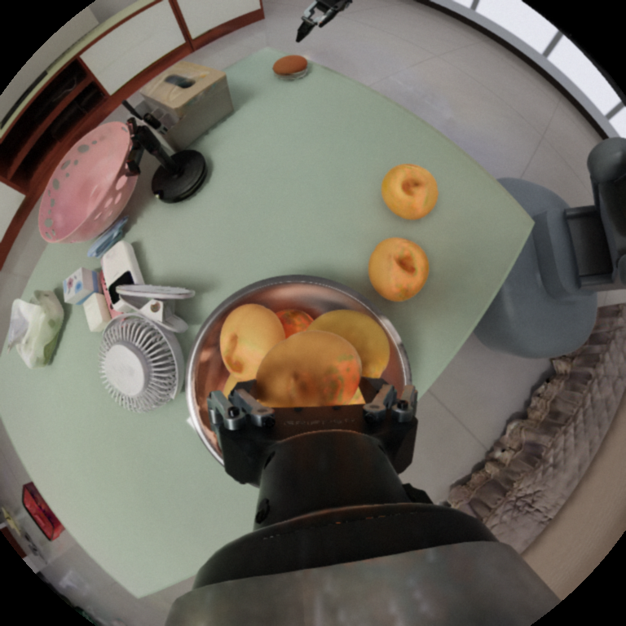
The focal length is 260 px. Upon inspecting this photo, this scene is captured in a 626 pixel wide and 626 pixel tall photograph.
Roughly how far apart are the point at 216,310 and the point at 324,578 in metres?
0.295

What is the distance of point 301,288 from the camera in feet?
0.999

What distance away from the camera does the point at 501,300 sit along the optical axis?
0.523 metres

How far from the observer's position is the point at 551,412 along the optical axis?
565 mm

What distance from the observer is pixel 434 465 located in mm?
711

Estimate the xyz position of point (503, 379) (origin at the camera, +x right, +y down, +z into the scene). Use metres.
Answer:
(0.670, 0.234, 0.735)

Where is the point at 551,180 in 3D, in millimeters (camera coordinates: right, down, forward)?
(1216, -676, 819)

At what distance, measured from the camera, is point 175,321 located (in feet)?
1.130

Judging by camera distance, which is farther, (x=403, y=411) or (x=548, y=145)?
(x=548, y=145)

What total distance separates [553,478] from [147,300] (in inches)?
39.41

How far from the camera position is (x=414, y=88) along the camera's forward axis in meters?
0.875

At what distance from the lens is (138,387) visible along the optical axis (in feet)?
0.977

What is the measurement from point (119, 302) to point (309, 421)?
0.388m

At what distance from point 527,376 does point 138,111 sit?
1415 mm

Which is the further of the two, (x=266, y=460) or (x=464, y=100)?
(x=464, y=100)

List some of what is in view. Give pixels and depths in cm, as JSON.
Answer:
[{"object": "small white fan", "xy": [143, 354], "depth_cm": 30.8}, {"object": "black phone stand", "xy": [165, 185], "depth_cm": 37.7}, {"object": "yellow peach", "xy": [413, 188], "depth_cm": 33.1}, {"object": "pink perforated bowl", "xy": [72, 218], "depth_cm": 37.0}]

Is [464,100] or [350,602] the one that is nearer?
[350,602]

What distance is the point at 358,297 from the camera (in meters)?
0.288
